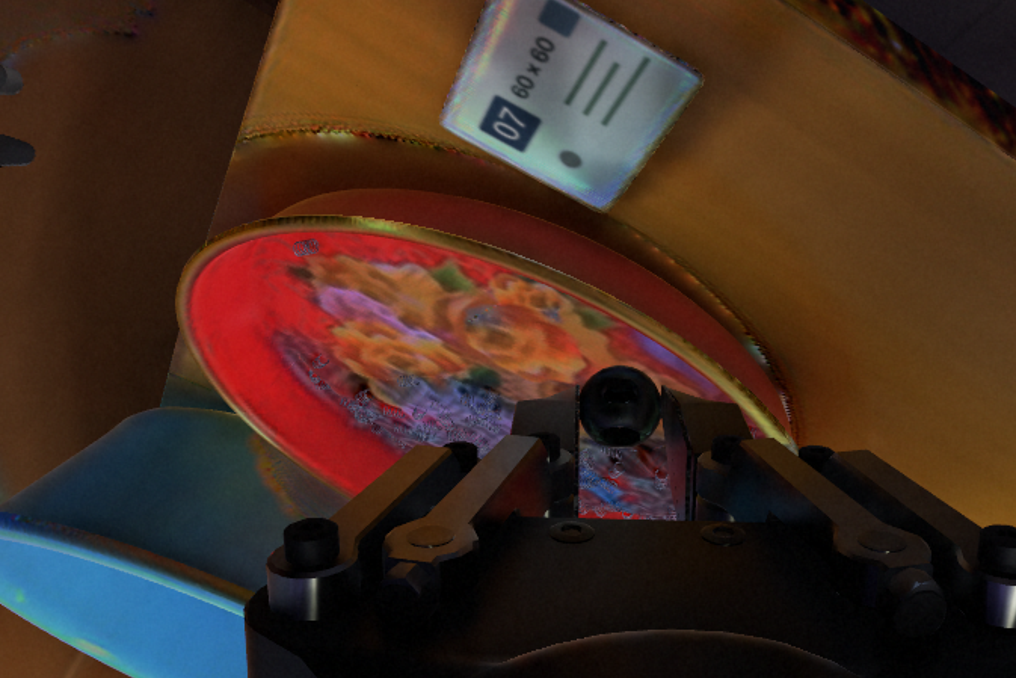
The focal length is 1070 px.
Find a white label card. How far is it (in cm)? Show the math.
Position in the image: (562, 64)
Edges: (469, 41), (658, 146)
Size in pixels = sqrt((658 - 469)^2 + (146 - 41)^2) = 216 px
Actual size ≈ 5.0 cm
Depth = focal length * actual size / size in pixels = 1070 * 5.0 / 216 = 24.8 cm
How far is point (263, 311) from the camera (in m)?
0.389
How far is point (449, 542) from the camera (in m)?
0.122
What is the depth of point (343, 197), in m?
0.304
